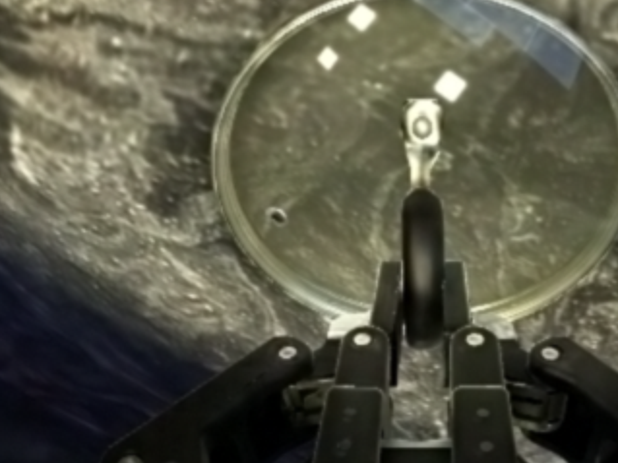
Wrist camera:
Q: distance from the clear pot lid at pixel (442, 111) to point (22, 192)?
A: Somewhere around 21.7 centimeters.
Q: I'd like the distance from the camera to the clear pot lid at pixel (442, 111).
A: 16.5 centimeters from the camera.
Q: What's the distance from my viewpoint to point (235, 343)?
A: It's roughly 31.1 centimeters from the lens.
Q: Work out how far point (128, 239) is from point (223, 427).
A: The distance is about 17.4 centimeters.
